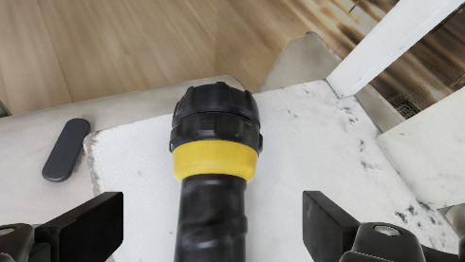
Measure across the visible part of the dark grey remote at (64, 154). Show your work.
True size ≈ 11.2 cm
Edge pixels: (51, 182), (83, 118)
Apparent size = √((83 − 51)² + (182 − 118)²) = 72 px
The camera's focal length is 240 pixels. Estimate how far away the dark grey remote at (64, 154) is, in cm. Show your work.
Distance = focal length × true size ÷ apparent size = 240 × 11.2 ÷ 72 = 37.3 cm
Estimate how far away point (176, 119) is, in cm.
16.9
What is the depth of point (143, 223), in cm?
17.0
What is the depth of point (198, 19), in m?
1.437
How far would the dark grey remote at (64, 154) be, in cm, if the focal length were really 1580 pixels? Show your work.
Distance = focal length × true size ÷ apparent size = 1580 × 11.2 ÷ 72 = 245.8 cm
